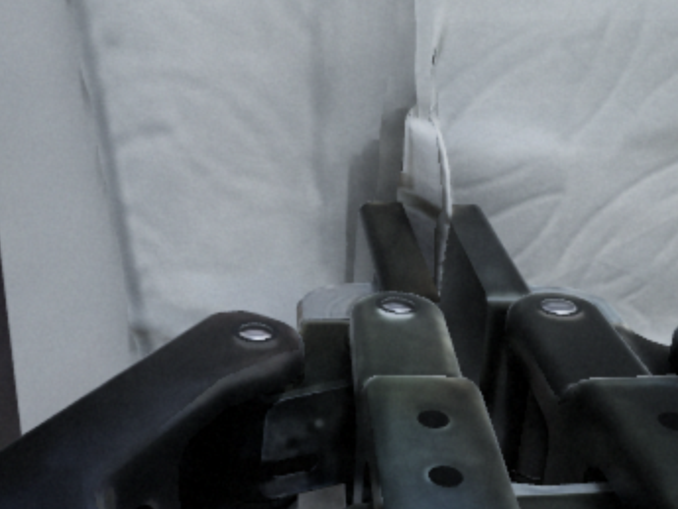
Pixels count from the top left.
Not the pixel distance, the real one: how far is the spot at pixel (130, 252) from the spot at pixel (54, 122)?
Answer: Roughly 1.2 inches.
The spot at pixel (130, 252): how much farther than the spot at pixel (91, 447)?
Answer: It's 4.1 inches farther away.
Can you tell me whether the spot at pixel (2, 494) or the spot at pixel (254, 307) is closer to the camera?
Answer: The spot at pixel (2, 494), it seems.
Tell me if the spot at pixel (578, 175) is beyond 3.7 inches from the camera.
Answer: Yes.
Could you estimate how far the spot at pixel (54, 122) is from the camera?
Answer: Approximately 7.5 inches.
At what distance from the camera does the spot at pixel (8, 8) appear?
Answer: Approximately 7.1 inches.
